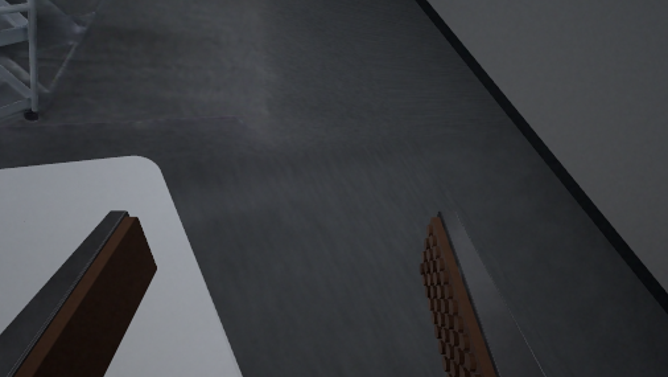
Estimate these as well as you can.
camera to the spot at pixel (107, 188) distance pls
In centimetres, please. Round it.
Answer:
It's roughly 51 centimetres from the lens.
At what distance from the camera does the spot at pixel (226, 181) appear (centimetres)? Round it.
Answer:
About 158 centimetres from the camera.
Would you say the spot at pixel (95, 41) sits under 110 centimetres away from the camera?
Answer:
No.
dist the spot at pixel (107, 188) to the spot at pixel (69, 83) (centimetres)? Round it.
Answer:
About 127 centimetres.
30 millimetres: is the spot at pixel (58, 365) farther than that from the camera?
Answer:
Yes.
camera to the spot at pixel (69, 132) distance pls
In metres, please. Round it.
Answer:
The depth is 1.36 metres.
